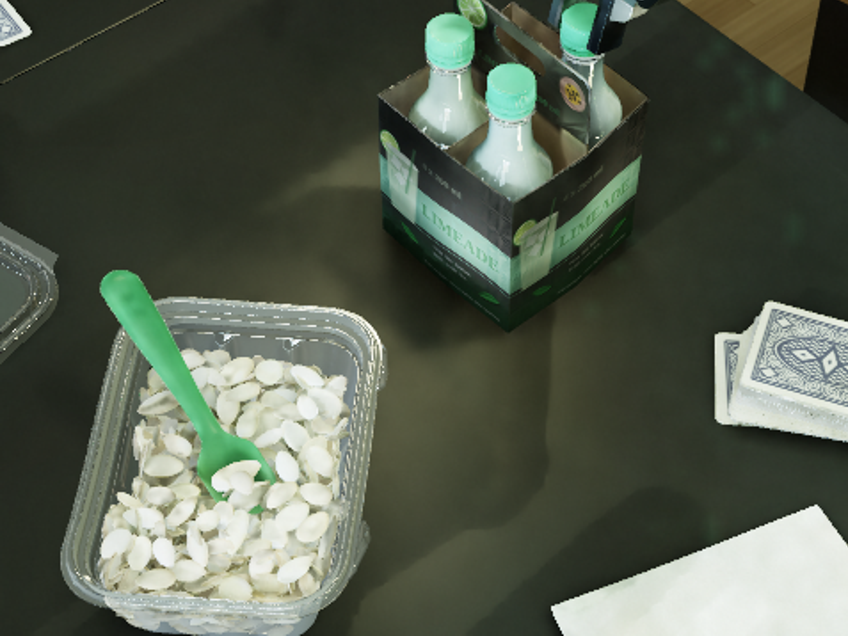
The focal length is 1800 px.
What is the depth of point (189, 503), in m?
0.893
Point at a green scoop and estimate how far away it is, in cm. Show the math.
Location: (164, 352)
Edges: (104, 277), (229, 464)
Apparent size = √((229 − 104)² + (464 − 277)²) = 225 px
True size ≈ 12.1 cm
Depth = focal length × true size / apparent size = 1800 × 12.1 / 225 = 96.8 cm
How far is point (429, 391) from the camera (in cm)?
100.8
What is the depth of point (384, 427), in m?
0.991
